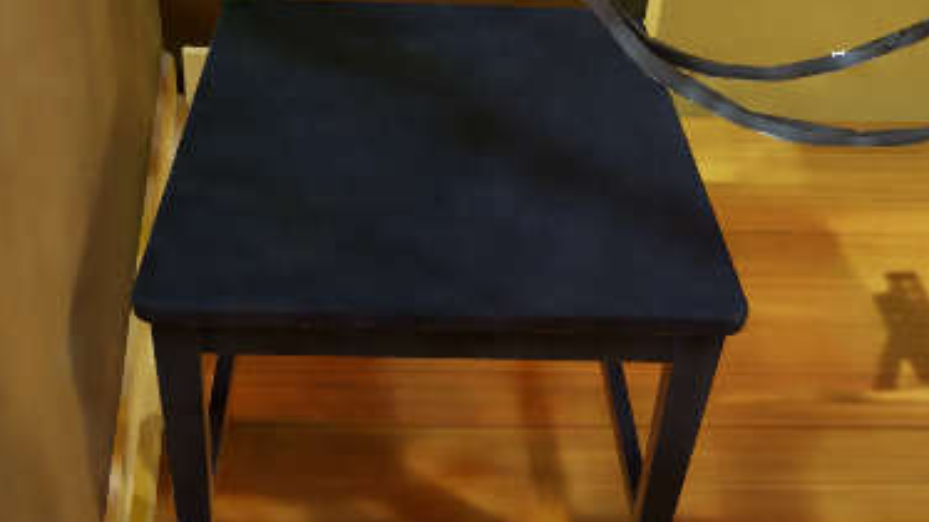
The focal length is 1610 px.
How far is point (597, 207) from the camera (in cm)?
137.1
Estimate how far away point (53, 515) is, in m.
1.29
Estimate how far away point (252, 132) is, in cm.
141.0
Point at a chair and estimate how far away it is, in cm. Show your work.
Position in the image: (381, 167)
Endpoints: (136, 276), (717, 362)
Apparent size = sqrt((717 - 136)**2 + (362 - 276)**2) = 587 px
True size ~ 48.2 cm
Distance from the camera = focal length * true size / apparent size = 1610 * 48.2 / 587 = 132.2 cm
